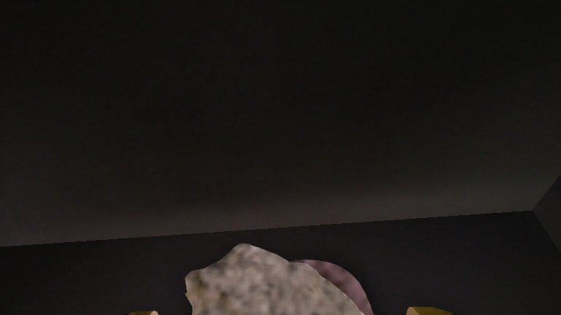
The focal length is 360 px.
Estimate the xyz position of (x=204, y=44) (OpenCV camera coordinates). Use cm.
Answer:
(-1.8, -2.6, 8.3)

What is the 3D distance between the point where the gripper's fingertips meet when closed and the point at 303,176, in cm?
4.7

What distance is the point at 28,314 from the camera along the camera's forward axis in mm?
119

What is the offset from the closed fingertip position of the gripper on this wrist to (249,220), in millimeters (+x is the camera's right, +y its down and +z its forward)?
(-12, -19, 45)

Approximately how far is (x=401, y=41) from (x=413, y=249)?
0.079 m

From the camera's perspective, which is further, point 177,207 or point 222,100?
point 177,207

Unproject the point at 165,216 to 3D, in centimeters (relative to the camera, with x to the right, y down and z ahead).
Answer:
(-4.2, 2.1, 13.0)

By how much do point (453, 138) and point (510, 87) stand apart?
21 mm

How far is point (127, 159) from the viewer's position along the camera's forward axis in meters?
0.108

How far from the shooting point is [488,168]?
12.1cm

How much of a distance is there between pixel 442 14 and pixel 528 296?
3.85 inches

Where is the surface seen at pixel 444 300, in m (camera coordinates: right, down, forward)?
(0.054, 0.047, 0.118)

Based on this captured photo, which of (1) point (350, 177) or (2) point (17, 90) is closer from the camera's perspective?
(2) point (17, 90)

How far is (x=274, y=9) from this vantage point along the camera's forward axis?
0.078 m

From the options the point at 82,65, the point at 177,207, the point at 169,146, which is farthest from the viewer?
the point at 177,207

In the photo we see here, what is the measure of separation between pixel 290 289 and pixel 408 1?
0.233 ft

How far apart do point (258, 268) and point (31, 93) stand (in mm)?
72

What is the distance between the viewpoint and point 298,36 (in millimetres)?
83

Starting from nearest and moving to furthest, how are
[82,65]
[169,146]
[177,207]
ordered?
1. [82,65]
2. [169,146]
3. [177,207]

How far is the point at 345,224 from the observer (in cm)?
14.0

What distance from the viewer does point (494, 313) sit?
0.114 meters

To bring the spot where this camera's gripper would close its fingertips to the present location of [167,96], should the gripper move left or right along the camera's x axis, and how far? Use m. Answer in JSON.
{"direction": "left", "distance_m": 0.030}

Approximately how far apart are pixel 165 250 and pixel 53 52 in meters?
0.079

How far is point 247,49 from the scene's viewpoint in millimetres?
85

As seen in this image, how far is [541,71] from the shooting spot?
0.309ft
